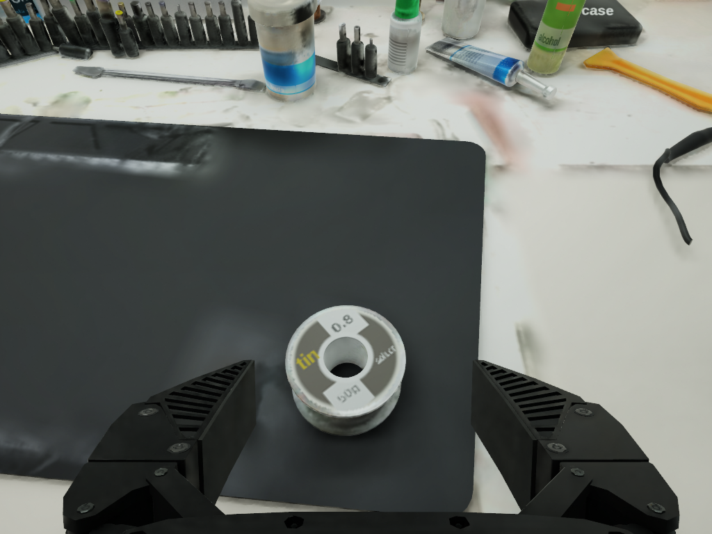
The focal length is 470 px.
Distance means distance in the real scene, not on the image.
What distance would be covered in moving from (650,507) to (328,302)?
7.77 inches

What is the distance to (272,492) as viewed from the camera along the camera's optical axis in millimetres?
215

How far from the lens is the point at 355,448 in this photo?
22.6 cm

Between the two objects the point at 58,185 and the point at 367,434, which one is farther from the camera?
the point at 58,185

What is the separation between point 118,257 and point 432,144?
23.5cm

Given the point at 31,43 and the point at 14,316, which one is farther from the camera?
the point at 31,43

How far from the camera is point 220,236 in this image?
30.7cm

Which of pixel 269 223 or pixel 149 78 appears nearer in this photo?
pixel 269 223

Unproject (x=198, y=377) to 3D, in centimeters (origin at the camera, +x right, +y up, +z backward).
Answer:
(-5.7, -4.0, -16.9)

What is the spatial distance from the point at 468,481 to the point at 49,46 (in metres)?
0.51

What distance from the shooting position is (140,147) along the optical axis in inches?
14.21

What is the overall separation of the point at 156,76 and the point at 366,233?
26.2cm

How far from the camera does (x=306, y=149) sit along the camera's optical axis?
1.175 ft

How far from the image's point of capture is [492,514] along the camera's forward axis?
0.234 feet

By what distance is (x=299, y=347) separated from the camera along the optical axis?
0.23 m

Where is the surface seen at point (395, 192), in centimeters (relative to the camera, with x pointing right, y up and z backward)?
(2.8, 5.2, -33.0)

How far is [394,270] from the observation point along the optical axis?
29.0 cm

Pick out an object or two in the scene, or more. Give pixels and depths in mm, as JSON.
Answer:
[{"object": "green alcohol bottle", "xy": [543, 57], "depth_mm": 413}, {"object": "green capped dropper bottle", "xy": [402, 50], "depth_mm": 408}, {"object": "silver double ended spudger", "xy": [87, 71], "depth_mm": 425}, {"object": "solder wire spool", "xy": [385, 354], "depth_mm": 224}, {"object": "yellow scraper", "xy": [685, 94], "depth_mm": 401}, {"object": "jar", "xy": [291, 49], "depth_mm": 365}]
